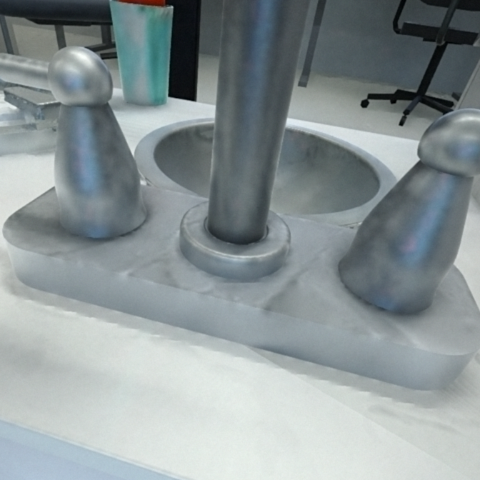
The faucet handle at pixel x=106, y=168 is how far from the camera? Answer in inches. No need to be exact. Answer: 4 inches.
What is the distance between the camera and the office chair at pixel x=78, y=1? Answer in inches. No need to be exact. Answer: 38 inches.
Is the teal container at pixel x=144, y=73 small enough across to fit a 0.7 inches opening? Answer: No.
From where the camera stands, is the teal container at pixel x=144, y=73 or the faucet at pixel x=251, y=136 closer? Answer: The faucet.
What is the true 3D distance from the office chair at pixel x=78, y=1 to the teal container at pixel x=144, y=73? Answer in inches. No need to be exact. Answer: 39 inches.
